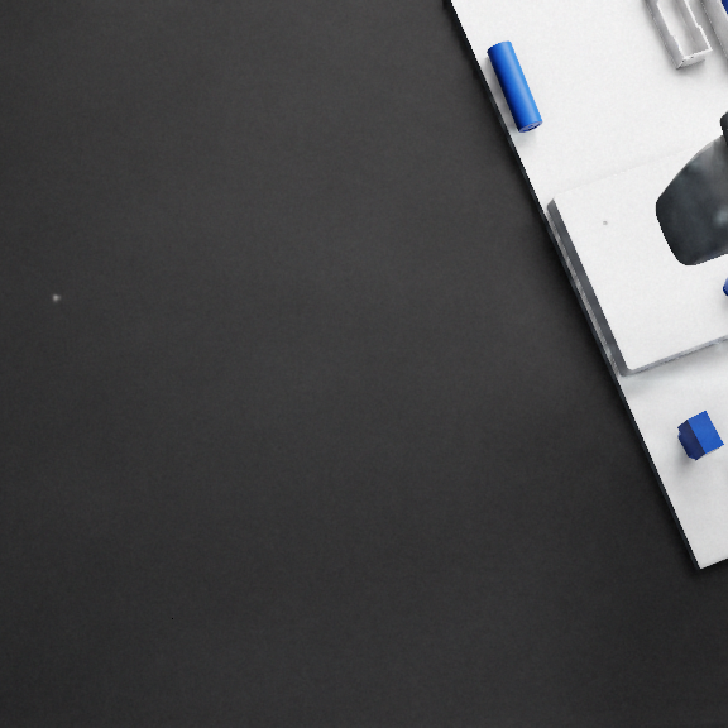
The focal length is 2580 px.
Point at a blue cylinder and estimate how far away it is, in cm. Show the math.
Pixel: (497, 52)
Endpoints: (497, 42), (532, 130)
Apparent size = √((532 − 497)² + (130 − 42)²) = 95 px
Real size ≈ 5.2 cm
Distance = focal length × real size ÷ apparent size = 2580 × 5.2 ÷ 95 = 141.2 cm
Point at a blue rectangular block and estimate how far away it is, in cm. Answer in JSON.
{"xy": [698, 442], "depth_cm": 137.7}
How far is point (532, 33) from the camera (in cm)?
144.8
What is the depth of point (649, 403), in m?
1.403
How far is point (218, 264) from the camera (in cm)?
137.1
